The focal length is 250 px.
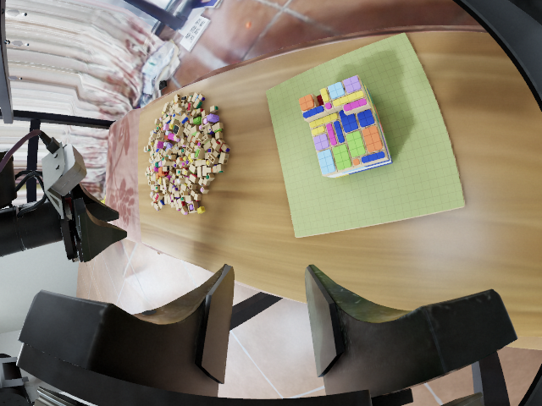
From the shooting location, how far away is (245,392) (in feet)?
3.362

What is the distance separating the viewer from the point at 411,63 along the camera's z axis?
0.206m

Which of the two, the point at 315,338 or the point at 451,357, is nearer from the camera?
the point at 451,357

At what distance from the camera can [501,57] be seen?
14.8 centimetres

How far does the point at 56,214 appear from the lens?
226mm

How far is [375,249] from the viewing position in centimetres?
24.7

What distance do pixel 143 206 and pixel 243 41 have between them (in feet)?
2.761

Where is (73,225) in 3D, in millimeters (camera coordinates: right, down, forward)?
(-254, 29, 254)

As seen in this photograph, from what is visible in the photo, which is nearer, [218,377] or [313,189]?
[218,377]

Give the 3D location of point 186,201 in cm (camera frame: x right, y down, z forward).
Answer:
(-14.2, -0.2, 40.8)

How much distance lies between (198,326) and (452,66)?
0.298m

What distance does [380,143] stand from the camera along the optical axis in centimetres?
19.8

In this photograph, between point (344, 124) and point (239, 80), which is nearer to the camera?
point (344, 124)

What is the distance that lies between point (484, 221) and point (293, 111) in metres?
0.245

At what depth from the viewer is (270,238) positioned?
12.72 inches

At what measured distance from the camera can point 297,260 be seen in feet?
0.989

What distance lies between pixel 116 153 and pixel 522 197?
0.874 meters

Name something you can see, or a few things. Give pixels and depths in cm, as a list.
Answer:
- white booklet (191, 37): 112.3 cm
